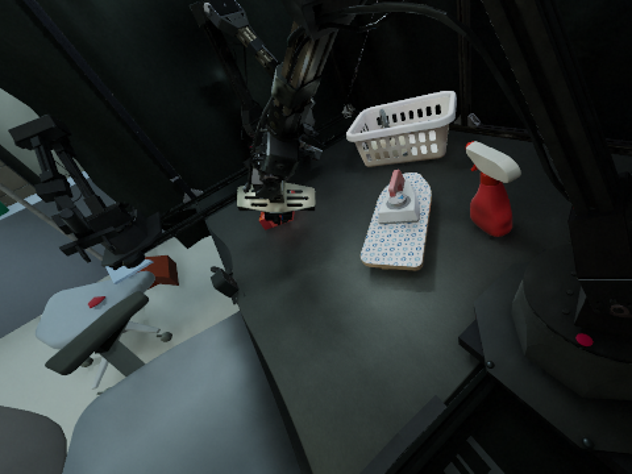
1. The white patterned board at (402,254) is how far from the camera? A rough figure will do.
0.42 m
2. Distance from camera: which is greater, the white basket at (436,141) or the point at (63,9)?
The point at (63,9)
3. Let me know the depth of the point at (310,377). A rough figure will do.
0.38 m
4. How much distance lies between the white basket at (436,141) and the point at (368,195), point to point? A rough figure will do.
0.21 m
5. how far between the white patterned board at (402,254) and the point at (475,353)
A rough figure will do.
0.18 m
